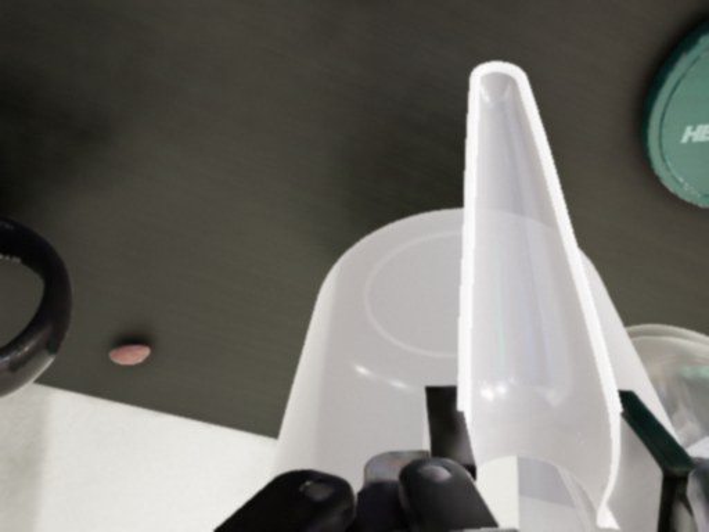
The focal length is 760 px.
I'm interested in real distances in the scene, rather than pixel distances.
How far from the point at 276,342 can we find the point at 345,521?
239 millimetres

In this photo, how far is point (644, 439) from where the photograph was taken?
0.451ft

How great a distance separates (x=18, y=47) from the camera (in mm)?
246

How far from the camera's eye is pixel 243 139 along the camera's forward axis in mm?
271

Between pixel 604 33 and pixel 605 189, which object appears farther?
pixel 605 189

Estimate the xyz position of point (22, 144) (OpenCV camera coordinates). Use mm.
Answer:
(-118, -43, 272)

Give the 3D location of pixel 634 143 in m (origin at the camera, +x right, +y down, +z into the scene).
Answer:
(0.100, -0.044, 0.273)

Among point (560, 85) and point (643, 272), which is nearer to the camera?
point (560, 85)

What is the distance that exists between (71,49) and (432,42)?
117mm

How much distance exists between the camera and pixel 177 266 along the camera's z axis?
0.314 m

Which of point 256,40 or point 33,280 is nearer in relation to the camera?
point 256,40

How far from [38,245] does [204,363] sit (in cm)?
11.6

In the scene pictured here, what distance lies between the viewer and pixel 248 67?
0.251 meters

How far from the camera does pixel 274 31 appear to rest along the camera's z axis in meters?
0.243

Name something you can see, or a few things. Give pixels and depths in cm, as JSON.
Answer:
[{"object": "black cup", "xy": [58, 290], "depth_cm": 24.7}, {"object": "almond", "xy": [132, 353], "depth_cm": 34.2}]

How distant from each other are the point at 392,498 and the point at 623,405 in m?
0.057

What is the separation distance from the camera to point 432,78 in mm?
255

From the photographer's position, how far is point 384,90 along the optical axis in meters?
0.258
